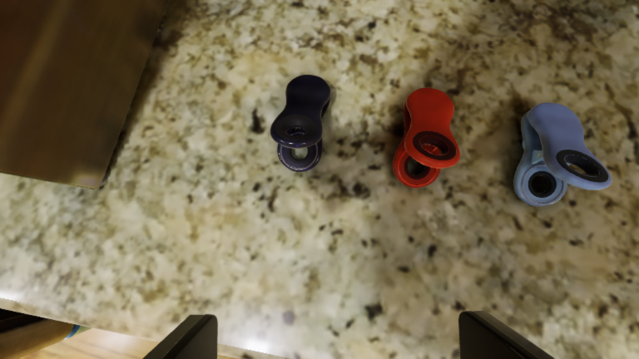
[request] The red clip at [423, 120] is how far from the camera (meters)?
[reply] 0.165 meters.
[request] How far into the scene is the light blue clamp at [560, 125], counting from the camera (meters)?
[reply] 0.164 meters.
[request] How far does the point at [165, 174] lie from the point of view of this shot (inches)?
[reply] 7.5 inches.
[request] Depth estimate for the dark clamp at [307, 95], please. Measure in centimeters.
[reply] 17.5 centimeters.
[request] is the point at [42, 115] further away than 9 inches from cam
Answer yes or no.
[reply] No.
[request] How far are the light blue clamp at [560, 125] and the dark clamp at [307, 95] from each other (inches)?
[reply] 6.6 inches.
